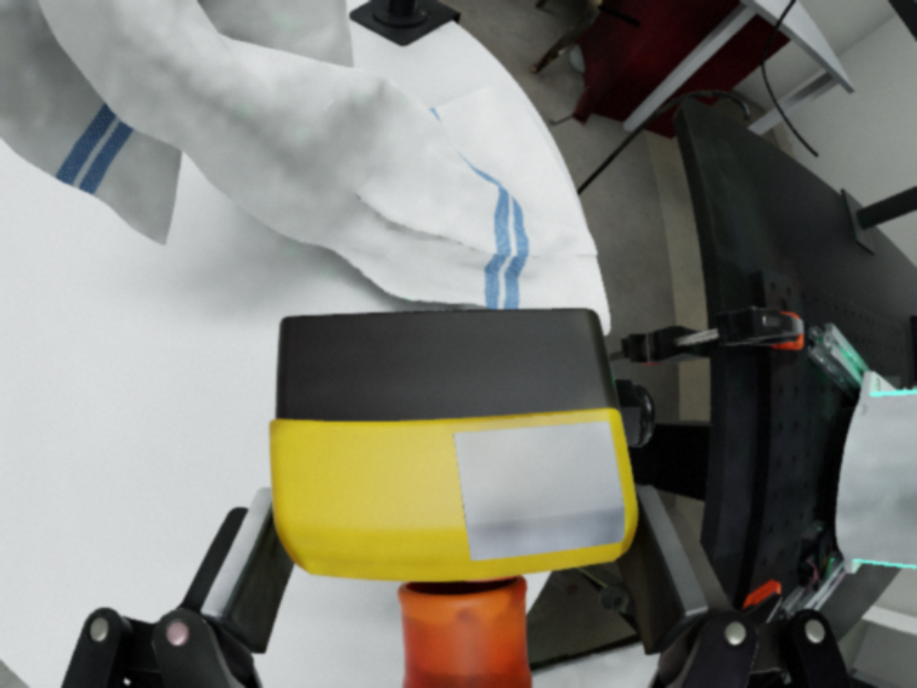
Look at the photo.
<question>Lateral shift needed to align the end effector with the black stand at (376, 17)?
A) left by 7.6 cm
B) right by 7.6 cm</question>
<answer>A) left by 7.6 cm</answer>
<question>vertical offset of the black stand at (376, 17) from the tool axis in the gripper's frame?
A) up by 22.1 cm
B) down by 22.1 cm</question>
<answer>A) up by 22.1 cm</answer>
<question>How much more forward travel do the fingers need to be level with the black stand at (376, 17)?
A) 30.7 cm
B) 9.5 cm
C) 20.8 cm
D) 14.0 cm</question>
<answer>A) 30.7 cm</answer>
